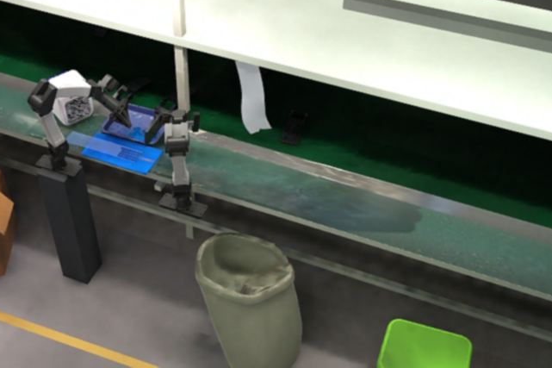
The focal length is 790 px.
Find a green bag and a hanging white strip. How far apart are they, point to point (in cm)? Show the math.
Green bag: at (233, 281), depth ≈ 355.2 cm
Hanging white strip: at (253, 93), depth ≈ 341.6 cm
Gap in the image plane ≈ 84.2 cm
Depth gap = 355.2 − 341.6 = 13.6 cm
Distance = √(gap in the image plane² + depth gap²) = √(84.2² + 13.6²) = 85.3 cm
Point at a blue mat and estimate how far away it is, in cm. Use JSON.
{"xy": [133, 162], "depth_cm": 350.7}
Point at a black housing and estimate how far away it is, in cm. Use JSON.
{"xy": [144, 82], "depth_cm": 394.7}
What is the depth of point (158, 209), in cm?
405.2
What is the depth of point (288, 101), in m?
3.888
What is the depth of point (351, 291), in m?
3.894
